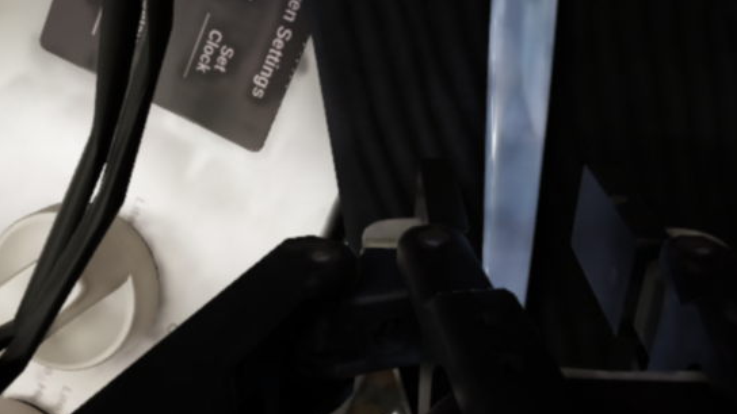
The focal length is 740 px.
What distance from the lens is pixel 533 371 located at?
83 mm

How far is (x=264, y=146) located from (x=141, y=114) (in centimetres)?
10.5

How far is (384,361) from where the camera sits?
0.121m

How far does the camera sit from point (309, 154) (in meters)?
0.216

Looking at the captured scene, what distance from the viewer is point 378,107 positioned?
0.186 metres

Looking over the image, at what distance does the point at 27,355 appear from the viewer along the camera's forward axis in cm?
11.8

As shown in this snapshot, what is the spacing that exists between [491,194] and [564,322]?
0.152ft

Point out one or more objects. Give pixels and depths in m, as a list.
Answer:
- blue fork (529, 11): 0.172 m

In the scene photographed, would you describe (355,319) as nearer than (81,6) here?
Yes

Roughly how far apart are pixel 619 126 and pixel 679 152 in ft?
0.060

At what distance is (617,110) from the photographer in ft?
0.611

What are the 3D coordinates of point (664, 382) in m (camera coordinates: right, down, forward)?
(0.038, 0.022, 0.093)

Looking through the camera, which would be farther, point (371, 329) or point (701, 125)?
point (701, 125)

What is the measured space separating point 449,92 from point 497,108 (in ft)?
0.044

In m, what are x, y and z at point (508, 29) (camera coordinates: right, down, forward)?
(0.033, -0.042, 0.173)

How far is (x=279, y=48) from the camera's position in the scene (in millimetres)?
211

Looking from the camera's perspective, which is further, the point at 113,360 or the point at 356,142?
the point at 113,360

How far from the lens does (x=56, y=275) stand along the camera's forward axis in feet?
0.383
